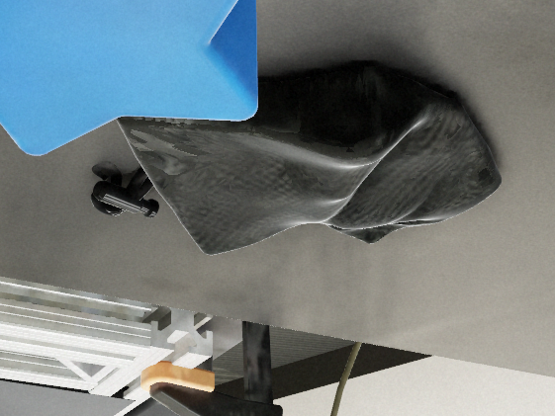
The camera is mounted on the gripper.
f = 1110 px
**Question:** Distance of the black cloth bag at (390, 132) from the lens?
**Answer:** 36 centimeters.

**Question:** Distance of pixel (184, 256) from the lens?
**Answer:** 51 centimeters.

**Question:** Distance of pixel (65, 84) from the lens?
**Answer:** 12 centimeters.

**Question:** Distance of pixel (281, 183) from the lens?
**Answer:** 41 centimeters.

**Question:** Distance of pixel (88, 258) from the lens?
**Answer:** 51 centimeters.

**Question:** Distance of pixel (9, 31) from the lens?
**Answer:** 11 centimeters.

